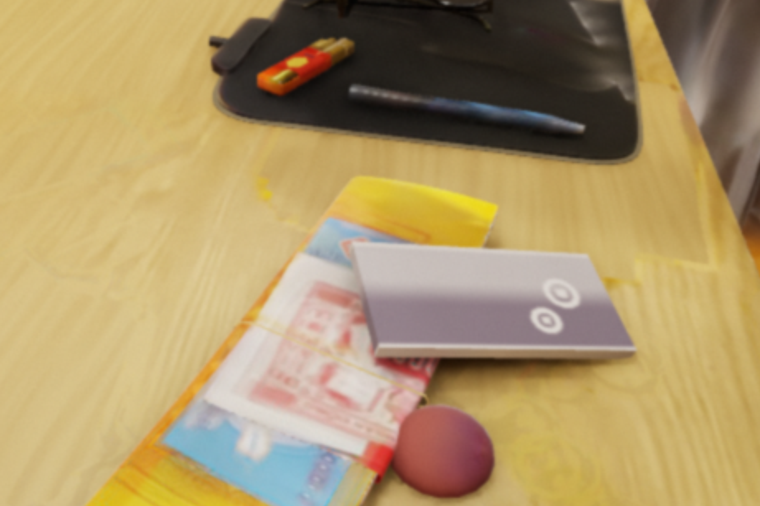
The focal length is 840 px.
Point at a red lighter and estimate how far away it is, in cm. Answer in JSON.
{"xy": [320, 53], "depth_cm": 53.9}
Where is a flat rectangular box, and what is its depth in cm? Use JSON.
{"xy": [427, 315], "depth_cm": 33.5}
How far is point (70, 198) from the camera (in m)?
0.44
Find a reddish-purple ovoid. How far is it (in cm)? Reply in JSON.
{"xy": [449, 444], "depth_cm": 29.8}
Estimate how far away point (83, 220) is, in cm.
42.5
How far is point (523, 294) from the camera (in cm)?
35.7
